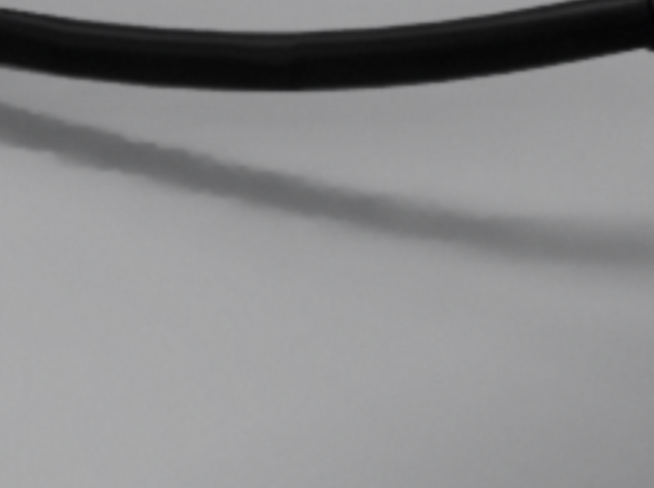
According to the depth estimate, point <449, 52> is 56.9 centimetres from the camera.
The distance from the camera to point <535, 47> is 56.6 centimetres.
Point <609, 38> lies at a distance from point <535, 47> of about 0.8 centimetres.
